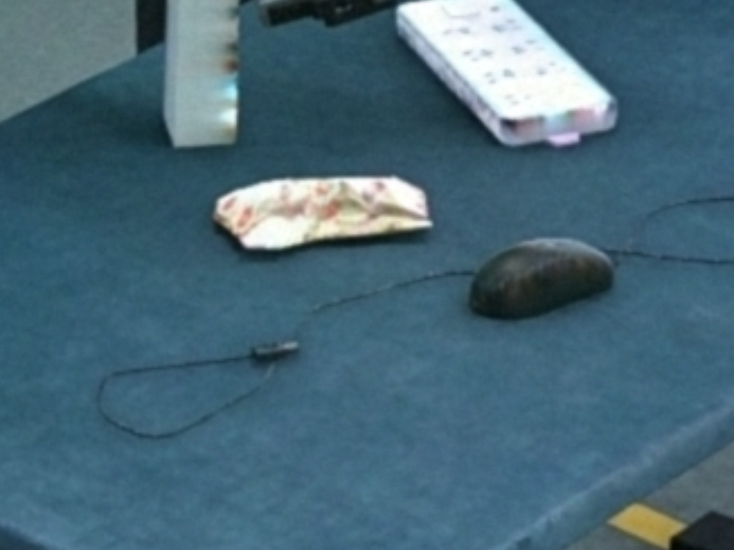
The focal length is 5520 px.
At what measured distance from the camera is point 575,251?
4046mm

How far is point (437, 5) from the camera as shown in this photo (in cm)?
445.6

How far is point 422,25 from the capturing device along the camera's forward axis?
4.42 m

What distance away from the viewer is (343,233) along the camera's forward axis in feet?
13.53

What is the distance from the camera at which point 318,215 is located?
162.79 inches

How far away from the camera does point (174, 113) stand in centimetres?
426.7

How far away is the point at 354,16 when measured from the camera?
4.20m

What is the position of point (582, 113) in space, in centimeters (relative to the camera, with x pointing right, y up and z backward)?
(16.7, 12.5, -428.8)

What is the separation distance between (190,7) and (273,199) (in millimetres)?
183

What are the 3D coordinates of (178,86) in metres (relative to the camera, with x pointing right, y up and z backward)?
(-0.145, 0.145, -4.252)

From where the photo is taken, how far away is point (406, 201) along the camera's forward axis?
4157mm
